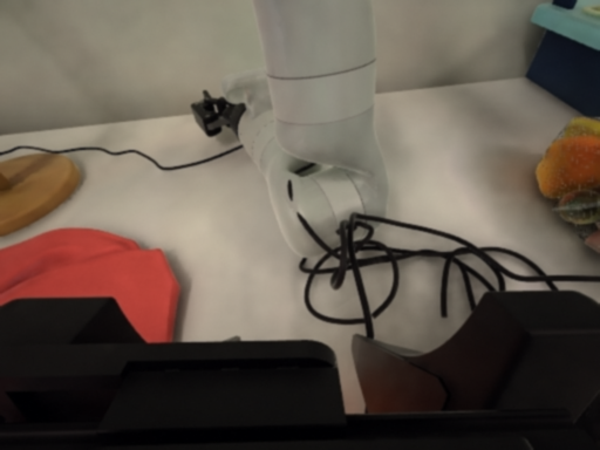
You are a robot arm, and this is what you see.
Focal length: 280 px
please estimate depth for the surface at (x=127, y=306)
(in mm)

231

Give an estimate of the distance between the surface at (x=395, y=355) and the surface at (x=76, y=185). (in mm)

444

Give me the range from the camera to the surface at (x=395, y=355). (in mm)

97

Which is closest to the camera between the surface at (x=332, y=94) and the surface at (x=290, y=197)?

surface at (x=332, y=94)

